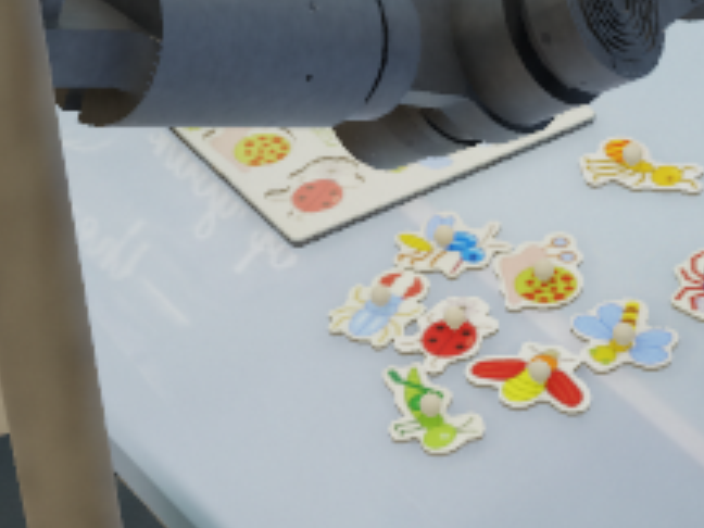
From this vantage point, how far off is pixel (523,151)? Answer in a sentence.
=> Measured from the camera, pixel (523,151) is 148.1 centimetres away.
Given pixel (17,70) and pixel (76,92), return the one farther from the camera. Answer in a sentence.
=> In terms of distance to the camera, between pixel (17,70) and pixel (76,92) the larger belongs to pixel (76,92).
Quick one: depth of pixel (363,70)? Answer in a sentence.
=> In this image, the depth of pixel (363,70) is roughly 88.9 centimetres.
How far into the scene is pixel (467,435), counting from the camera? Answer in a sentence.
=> In camera coordinates, pixel (467,435) has a depth of 127.7 centimetres.
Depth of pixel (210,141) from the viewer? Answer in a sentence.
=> From the viewpoint of this photo, pixel (210,141) is 150.5 centimetres away.
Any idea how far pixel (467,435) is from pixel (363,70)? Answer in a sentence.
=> The straight-line distance between pixel (467,435) and pixel (363,70) is 42.5 centimetres.
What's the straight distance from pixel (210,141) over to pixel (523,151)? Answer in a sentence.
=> The actual distance between pixel (210,141) and pixel (523,151) is close to 19.6 centimetres.
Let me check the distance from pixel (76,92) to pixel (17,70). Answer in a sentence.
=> The segment joining pixel (76,92) and pixel (17,70) has a length of 37.4 centimetres.
